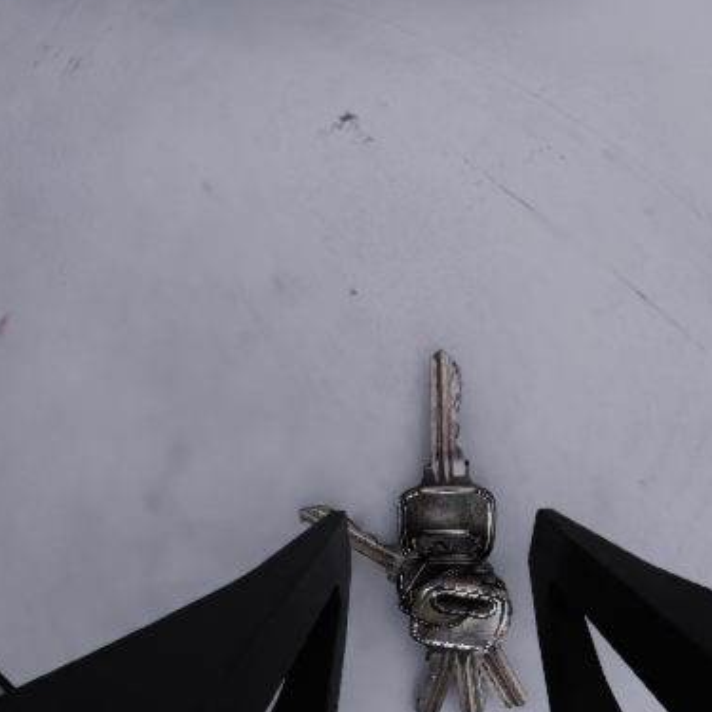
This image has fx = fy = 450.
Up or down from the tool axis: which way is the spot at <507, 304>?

up

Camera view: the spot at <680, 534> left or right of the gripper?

right

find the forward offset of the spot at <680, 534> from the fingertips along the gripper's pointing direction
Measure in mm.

approx. 19 mm

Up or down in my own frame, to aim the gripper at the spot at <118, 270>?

up

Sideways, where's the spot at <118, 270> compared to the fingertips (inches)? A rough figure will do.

4 in to the left

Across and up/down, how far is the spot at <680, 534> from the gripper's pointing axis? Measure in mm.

72 mm to the right, 20 mm down

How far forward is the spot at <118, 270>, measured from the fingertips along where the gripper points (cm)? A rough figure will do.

approx. 4 cm

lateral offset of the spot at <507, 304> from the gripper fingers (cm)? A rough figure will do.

2 cm to the right

